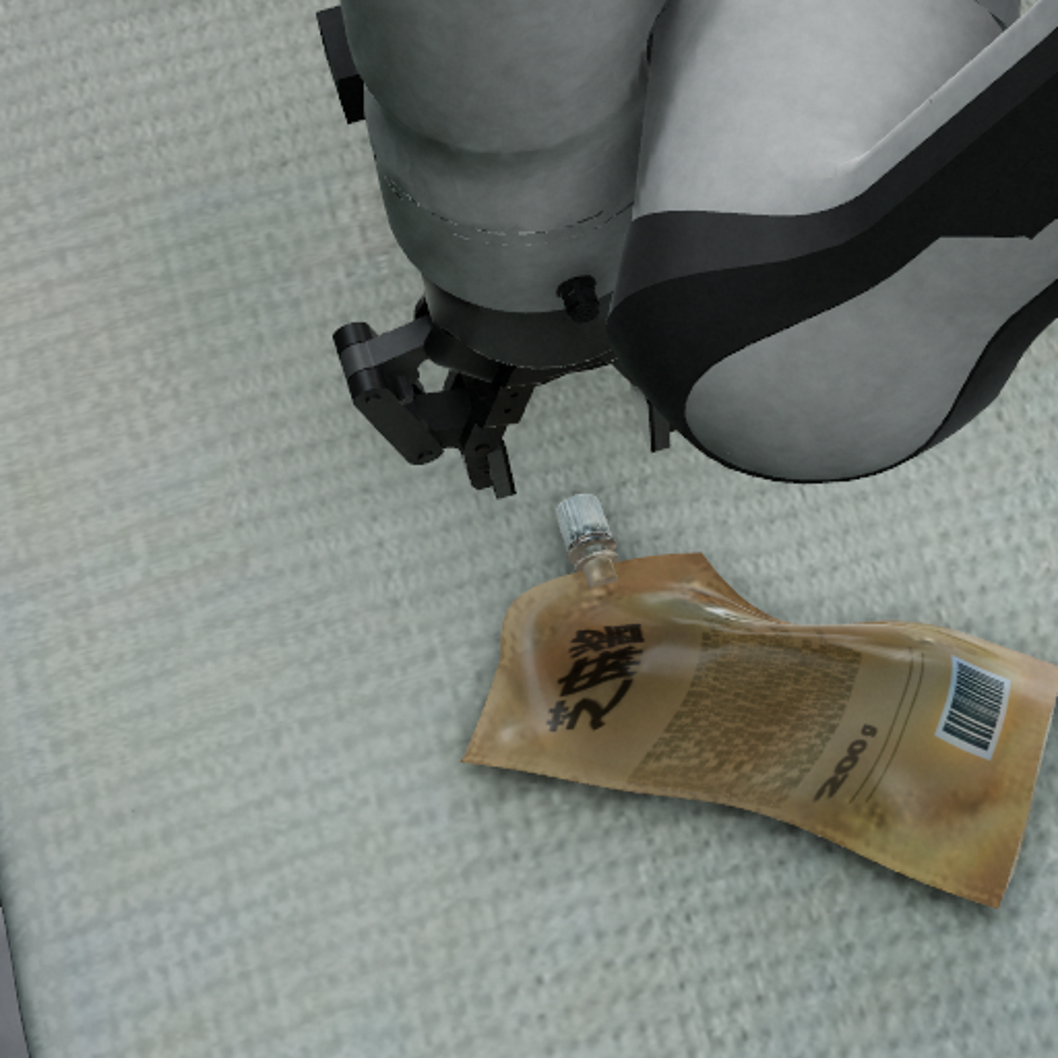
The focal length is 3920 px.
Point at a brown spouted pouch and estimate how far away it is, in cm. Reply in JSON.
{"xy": [614, 691], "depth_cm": 129.5}
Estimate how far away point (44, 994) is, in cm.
128.5
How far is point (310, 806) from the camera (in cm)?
130.7
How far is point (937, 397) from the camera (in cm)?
96.8
